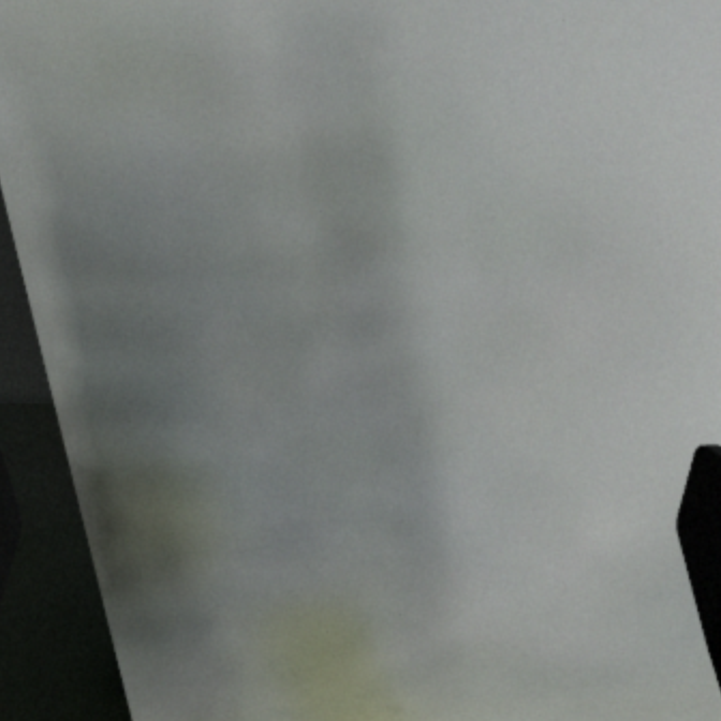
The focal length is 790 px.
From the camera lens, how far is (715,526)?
0.314 ft

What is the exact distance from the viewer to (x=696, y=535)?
10.1 centimetres

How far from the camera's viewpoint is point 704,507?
3.89 inches

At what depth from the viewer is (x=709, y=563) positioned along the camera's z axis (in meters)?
0.10

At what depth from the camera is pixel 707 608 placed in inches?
3.84

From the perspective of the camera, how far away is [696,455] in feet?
0.33

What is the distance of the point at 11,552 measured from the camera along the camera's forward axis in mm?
105
